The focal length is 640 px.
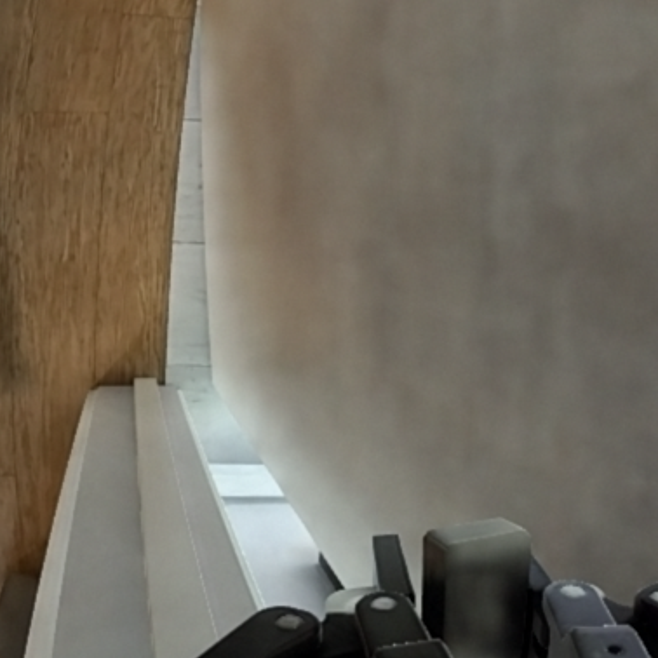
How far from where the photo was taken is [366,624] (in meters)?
0.107

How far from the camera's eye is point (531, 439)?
7.77 inches

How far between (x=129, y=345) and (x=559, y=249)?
0.910 m

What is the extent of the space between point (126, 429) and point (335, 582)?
0.318m

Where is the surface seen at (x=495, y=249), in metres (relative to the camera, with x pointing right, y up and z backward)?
(0.056, 0.028, -0.215)

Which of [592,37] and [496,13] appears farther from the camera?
[496,13]

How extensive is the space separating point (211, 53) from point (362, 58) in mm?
597

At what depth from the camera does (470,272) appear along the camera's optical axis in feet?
0.760

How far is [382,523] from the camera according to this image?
0.330m

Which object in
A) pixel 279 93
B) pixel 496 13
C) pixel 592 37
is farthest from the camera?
pixel 279 93

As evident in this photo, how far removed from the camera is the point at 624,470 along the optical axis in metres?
0.155

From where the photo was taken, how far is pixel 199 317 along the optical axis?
103.2cm

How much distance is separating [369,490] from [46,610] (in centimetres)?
22.1

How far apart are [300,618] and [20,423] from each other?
990 mm

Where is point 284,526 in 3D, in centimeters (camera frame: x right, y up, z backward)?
(-6.3, -27.9, -87.7)

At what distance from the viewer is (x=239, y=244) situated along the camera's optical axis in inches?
27.33

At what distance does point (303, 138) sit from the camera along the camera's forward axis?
431 mm

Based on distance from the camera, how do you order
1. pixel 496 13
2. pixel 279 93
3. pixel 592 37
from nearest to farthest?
pixel 592 37
pixel 496 13
pixel 279 93

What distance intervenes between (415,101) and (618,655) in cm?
23.4

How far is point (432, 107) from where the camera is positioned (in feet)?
0.822

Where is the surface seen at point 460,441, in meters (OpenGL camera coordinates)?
(0.052, -0.043, -0.244)
